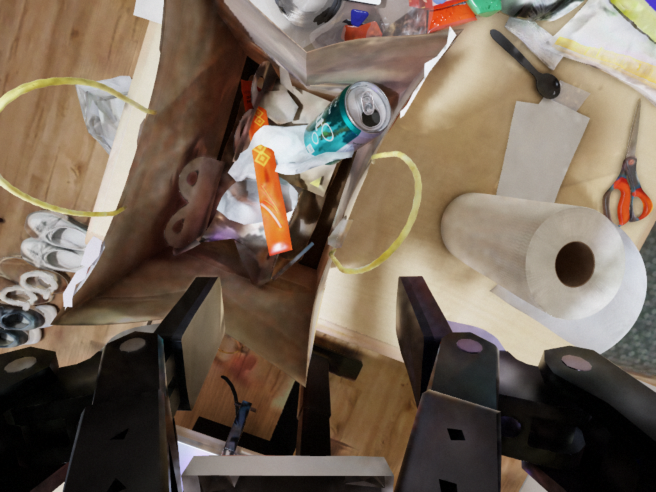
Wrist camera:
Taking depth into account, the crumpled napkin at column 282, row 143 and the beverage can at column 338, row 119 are 9.7 cm apart.
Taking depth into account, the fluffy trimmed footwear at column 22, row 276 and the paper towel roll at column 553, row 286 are 156.7 cm apart.
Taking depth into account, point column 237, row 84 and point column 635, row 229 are 70.5 cm apart.
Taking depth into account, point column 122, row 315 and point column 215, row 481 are 29.3 cm apart.
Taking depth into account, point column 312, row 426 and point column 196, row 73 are 88.8 cm apart.
